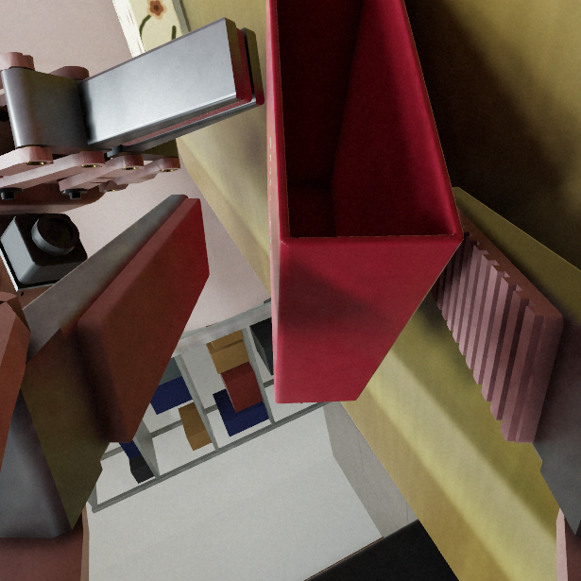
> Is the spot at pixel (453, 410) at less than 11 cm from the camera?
No
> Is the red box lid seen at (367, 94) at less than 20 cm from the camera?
Yes
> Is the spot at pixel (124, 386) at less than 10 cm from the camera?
Yes
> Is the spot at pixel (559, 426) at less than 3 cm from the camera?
No
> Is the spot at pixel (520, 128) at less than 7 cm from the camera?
No
